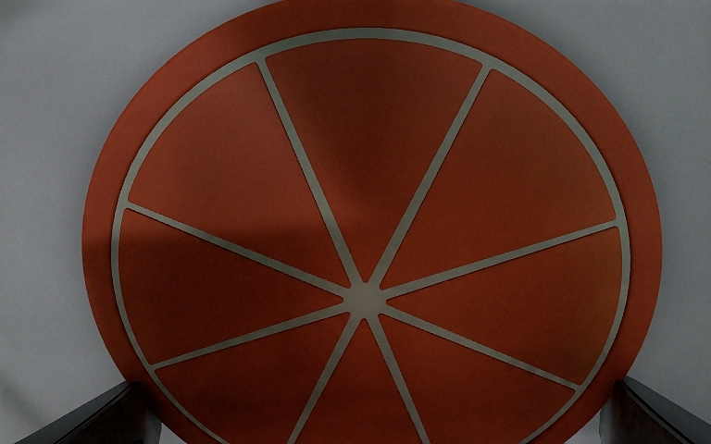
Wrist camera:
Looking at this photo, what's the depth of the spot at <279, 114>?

Along the camera's viewing axis, the spot at <279, 114> is 7.7 centimeters out.

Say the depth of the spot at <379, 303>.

The distance between the lens and the spot at <379, 303> is 8.8 centimeters.

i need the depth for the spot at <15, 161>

Looking through the camera, the spot at <15, 161> is about 10.6 centimeters away.

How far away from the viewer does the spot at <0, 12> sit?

The distance from the camera to the spot at <0, 12> is 9.4 centimeters.

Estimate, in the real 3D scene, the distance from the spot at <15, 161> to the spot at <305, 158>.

The vector from the spot at <15, 161> to the spot at <305, 158> has a length of 6.9 centimeters.

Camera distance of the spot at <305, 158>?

Measured from the camera, the spot at <305, 158> is 7.9 centimeters away.

